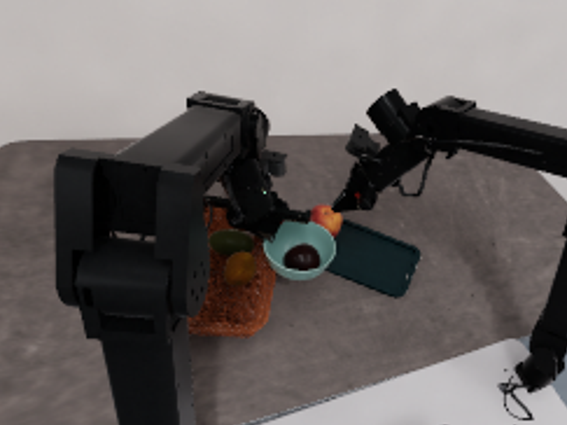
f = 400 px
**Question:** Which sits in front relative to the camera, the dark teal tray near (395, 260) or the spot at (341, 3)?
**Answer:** dark teal tray near (395, 260)

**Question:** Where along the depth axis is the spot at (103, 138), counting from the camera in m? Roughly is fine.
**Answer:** 1.16

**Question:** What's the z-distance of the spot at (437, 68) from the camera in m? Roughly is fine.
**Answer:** 1.16

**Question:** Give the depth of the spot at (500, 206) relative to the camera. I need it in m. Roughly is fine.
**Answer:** 1.03

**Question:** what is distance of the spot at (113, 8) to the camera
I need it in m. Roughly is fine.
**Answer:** 0.99

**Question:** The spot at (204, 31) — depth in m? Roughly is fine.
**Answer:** 1.03

